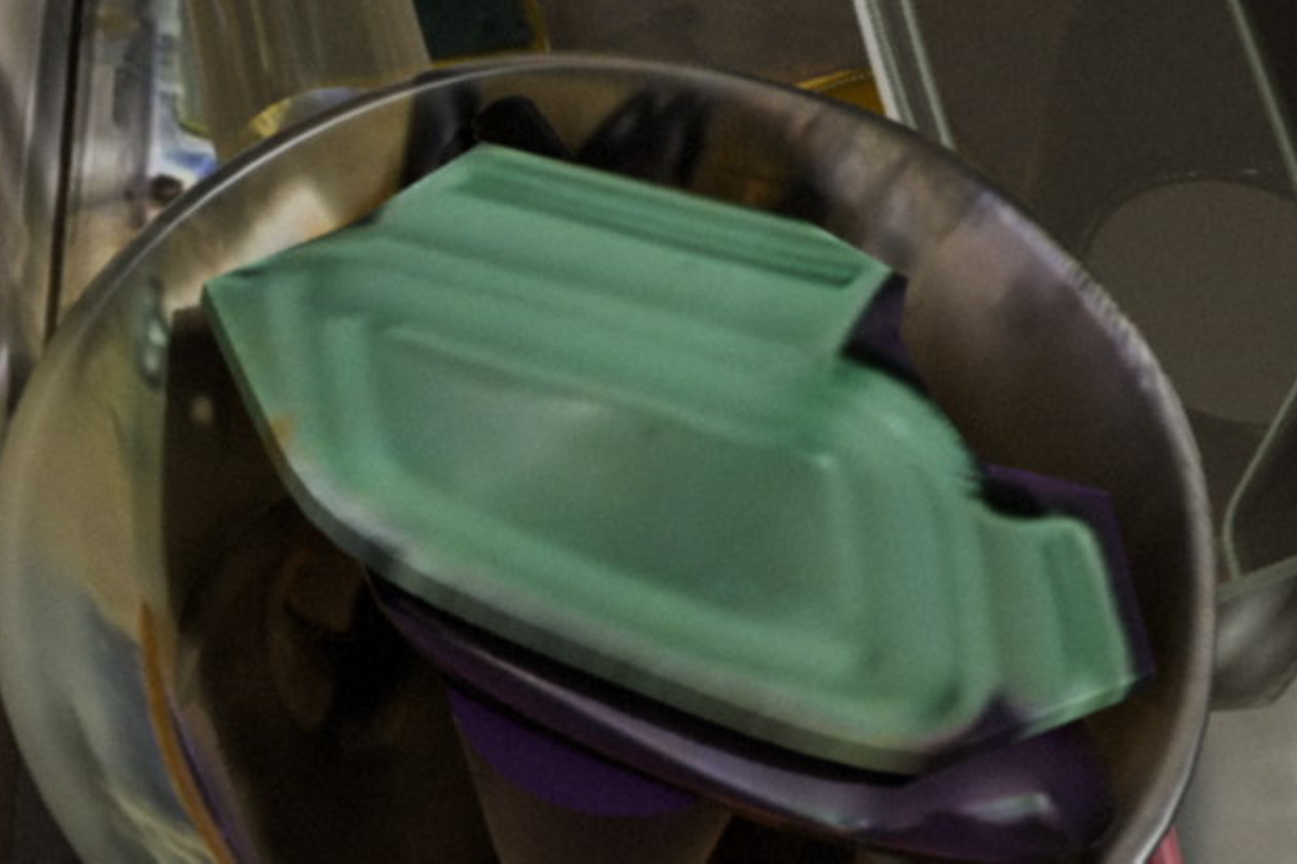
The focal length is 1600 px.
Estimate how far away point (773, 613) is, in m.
0.297
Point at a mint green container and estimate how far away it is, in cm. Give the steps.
Location: (931, 596)
Edge pixels: (243, 264), (1144, 625)
Span in the image = sqrt((1144 - 243)**2 + (625 - 264)**2) = 971 px
Real span ~ 19.6 cm
Distance from the camera = focal length * real span / span in the image = 1600 * 19.6 / 971 = 32.3 cm
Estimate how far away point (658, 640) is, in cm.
29.0
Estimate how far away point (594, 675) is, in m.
0.298
